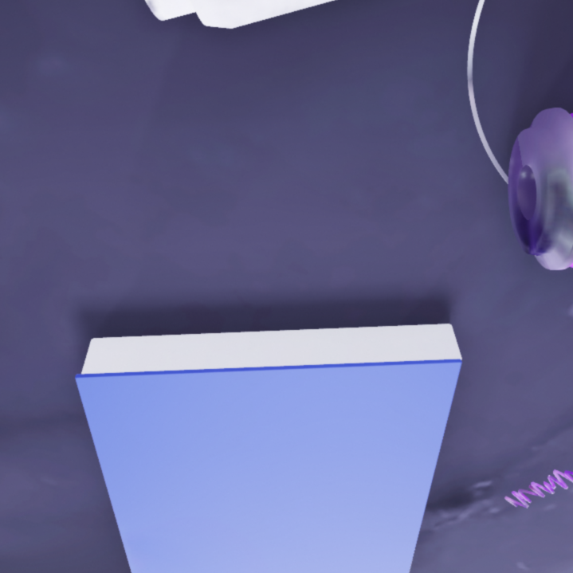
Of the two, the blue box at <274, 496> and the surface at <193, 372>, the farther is the blue box at <274, 496>.
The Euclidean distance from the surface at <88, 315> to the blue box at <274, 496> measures 2.0 in.
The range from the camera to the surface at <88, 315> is 4.4 in.
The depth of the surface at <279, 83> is 3.4 in.
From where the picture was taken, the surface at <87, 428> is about 5.1 in away.
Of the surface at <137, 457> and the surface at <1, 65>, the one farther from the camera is the surface at <137, 457>.
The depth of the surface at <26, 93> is 3.4 in.
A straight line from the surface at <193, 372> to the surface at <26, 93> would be 1.9 in long.
